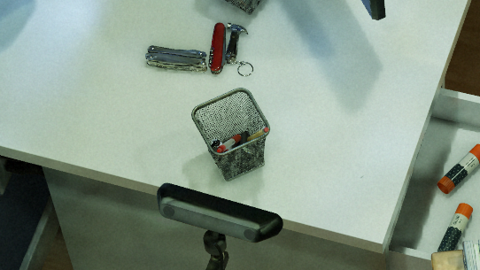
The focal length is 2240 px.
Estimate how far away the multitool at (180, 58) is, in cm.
362.7
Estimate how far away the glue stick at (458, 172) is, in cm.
382.7
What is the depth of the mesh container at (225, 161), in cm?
344.6
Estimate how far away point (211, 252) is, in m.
2.968
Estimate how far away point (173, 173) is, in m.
3.481
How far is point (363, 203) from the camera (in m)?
3.456
